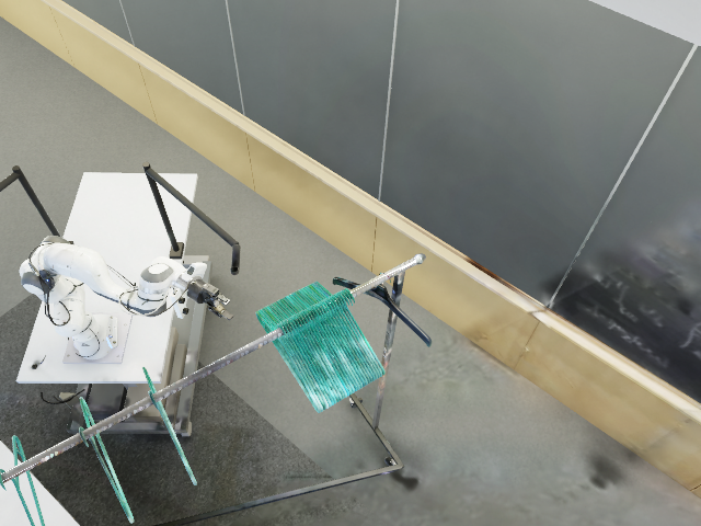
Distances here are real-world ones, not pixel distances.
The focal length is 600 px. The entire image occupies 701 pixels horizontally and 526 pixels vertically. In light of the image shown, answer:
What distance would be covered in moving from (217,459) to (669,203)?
2.42m

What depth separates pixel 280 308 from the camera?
1.98 m

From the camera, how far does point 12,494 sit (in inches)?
89.91

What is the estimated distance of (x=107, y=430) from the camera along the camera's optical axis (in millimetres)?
3005

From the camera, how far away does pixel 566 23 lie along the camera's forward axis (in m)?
1.92

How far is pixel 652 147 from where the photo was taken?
200.0 cm

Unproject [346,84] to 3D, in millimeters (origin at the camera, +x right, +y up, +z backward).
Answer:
(-18, 844, -2826)

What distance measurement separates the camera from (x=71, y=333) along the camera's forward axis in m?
2.28

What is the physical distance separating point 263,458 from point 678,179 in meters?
2.31

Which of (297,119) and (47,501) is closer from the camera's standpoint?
(47,501)

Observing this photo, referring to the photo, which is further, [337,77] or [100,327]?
[337,77]

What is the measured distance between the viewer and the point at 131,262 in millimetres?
2895

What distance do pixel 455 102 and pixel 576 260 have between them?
85.3 cm

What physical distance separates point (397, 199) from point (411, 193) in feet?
0.44

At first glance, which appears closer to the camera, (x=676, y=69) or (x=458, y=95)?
(x=676, y=69)

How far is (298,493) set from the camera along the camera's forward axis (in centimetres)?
287.0

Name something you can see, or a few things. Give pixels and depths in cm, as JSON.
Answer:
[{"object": "green hanger", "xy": [318, 408], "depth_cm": 180.0}, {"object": "silver clothes rail", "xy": [374, 422], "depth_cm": 299.8}, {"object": "black hanger", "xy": [383, 297], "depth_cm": 195.0}]

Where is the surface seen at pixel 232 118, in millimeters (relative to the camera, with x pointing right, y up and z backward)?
(-721, 883, -3654)
